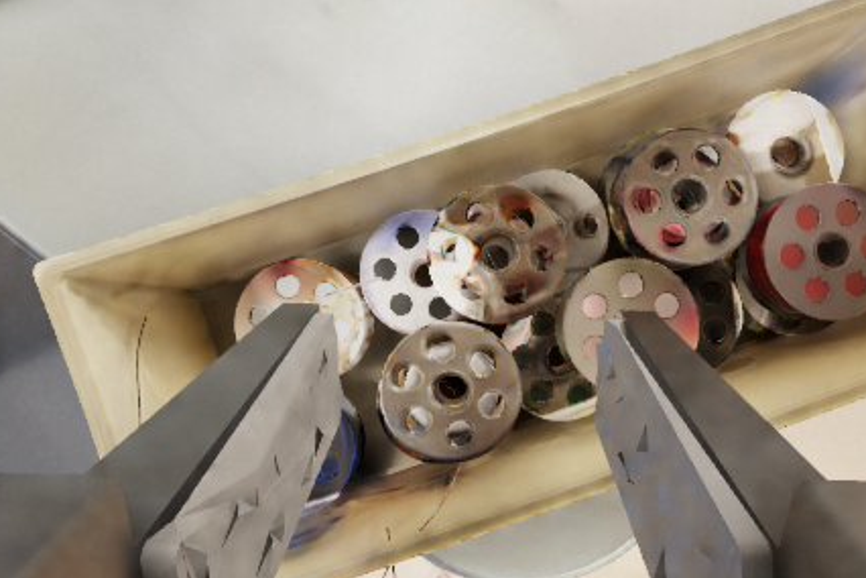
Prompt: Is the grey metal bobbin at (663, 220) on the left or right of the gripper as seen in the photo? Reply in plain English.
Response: In this image, the grey metal bobbin at (663, 220) sits on the gripper's right.

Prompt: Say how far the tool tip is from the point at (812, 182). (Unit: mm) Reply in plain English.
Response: The point at (812, 182) sits 91 mm from the gripper's fingertips.

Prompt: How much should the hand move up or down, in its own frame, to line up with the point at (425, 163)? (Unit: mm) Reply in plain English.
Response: The gripper's vertical error to the point at (425, 163), expressed in its own frame, is 22 mm up.

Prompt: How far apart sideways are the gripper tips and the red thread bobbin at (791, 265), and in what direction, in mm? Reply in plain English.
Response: Measured left/right from the fingertips, the red thread bobbin at (791, 265) sits 61 mm right.

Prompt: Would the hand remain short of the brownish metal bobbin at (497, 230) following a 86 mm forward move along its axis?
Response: no

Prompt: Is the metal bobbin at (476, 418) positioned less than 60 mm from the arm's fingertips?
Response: yes

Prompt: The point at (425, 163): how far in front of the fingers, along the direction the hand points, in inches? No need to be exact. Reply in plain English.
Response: Projected onto the approach axis, the distance from the fingertips to the point at (425, 163) comes to 1 in.

